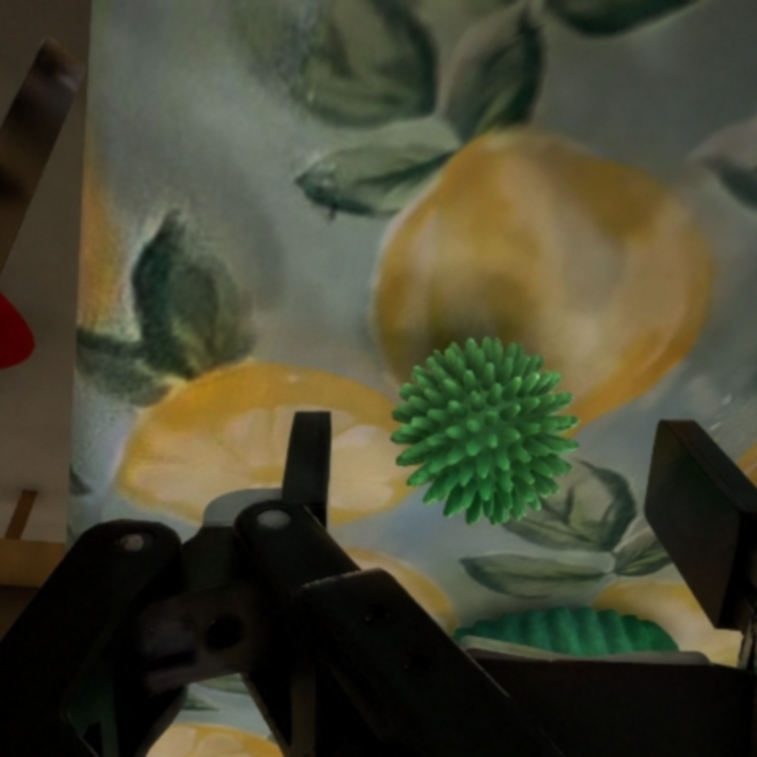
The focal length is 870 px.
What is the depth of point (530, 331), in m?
0.191
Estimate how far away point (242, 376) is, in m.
0.200
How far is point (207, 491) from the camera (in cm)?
23.1
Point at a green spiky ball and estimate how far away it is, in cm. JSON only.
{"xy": [477, 418], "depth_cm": 17.0}
